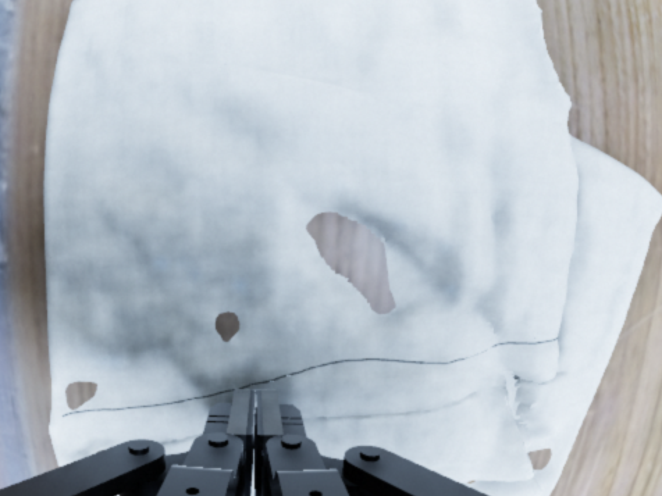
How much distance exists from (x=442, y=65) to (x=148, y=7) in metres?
0.091

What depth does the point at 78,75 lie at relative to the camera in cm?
14.0

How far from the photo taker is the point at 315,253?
0.158 m

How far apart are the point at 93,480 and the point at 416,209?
115mm

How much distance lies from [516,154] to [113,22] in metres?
0.132

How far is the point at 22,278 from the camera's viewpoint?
14.6 centimetres

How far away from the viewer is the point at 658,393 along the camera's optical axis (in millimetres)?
184

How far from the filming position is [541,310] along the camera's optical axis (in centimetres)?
15.7

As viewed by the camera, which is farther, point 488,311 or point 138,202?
point 488,311

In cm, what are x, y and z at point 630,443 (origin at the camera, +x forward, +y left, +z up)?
(18.5, -14.1, -8.0)

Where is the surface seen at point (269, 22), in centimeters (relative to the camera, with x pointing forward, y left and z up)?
(14.4, 1.7, 7.1)

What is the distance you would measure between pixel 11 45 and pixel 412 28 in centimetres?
13.3

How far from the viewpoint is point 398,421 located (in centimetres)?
15.9

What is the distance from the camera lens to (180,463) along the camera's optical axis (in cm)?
10.3

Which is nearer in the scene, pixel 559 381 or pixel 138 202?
pixel 138 202

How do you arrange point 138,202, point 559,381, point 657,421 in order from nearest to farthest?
point 138,202
point 559,381
point 657,421

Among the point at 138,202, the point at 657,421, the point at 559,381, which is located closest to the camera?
the point at 138,202

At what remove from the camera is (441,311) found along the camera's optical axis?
0.162 metres

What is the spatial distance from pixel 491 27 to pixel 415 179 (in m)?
0.061

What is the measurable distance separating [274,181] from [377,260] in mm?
42

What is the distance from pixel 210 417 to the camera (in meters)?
0.132

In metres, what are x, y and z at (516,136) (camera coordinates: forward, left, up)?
(0.147, -0.058, 0.036)

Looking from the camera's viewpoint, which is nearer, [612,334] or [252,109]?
[252,109]
